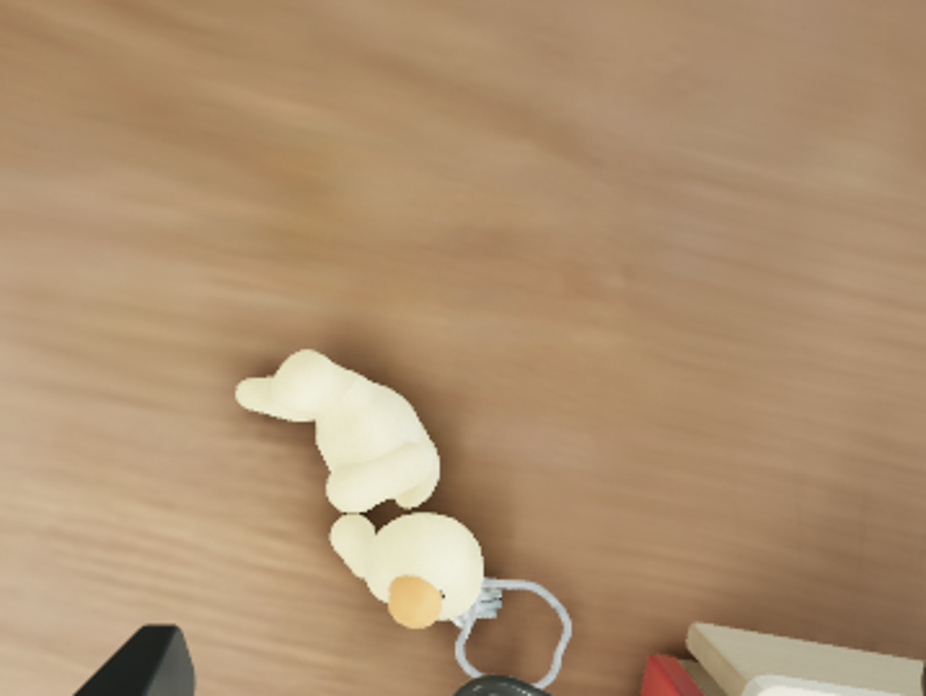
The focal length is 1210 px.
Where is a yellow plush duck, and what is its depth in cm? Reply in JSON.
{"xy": [340, 399], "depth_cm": 33.7}
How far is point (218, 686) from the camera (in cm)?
36.9
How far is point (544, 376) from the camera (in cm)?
36.6
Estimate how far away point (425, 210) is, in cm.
35.5
